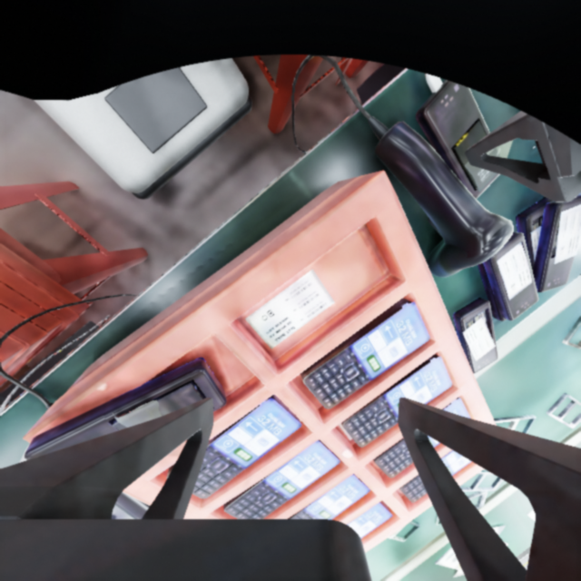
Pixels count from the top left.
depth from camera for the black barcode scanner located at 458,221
around 8.1 inches
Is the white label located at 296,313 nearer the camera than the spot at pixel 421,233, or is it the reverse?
the white label located at 296,313
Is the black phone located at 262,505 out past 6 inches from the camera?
yes
